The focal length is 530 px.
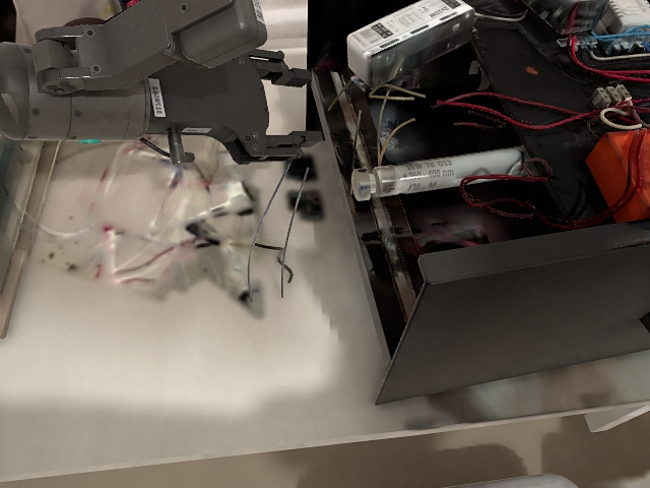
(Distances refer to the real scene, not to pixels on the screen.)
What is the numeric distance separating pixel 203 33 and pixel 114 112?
3.89 inches

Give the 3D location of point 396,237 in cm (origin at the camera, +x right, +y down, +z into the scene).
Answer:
(6.4, -0.6, 47.1)

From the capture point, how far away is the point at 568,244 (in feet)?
1.006

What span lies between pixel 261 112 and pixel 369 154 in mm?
147

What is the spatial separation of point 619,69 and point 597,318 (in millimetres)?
214

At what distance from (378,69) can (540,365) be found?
317mm

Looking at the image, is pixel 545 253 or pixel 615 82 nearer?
pixel 545 253

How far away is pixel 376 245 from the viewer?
1.516ft

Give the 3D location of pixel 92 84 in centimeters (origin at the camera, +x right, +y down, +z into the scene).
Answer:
(-13.1, -9.0, 29.9)

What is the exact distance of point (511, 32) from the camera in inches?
18.82

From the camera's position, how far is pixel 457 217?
1.610 feet

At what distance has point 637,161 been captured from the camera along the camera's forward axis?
35.1 centimetres

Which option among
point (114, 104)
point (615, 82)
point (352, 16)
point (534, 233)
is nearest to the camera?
point (114, 104)

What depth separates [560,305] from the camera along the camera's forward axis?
37.0 cm

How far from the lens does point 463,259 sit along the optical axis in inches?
11.75

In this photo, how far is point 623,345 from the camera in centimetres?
50.7

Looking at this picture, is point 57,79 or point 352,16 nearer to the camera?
point 57,79
